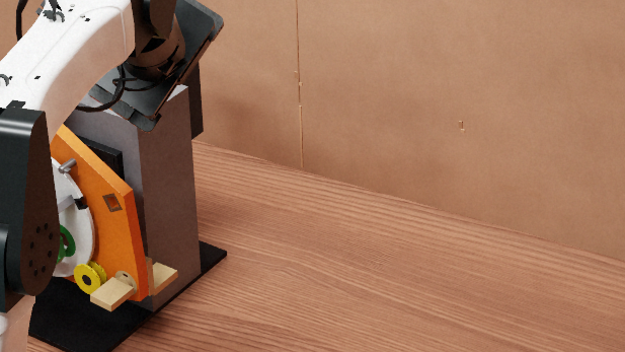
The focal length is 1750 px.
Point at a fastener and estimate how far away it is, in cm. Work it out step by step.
Position in the image: (109, 296)
Opposite edges: (98, 305), (129, 280)
Span in the image = sqrt((129 - 98)^2 + (305 - 280)^2) = 40 px
Real span: about 4.0 cm
Distance = focal length * real span / span in the image = 1750 * 4.0 / 40 = 175.0 cm
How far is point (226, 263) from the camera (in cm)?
183.1
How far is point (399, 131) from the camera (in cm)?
188.0
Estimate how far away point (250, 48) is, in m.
1.930
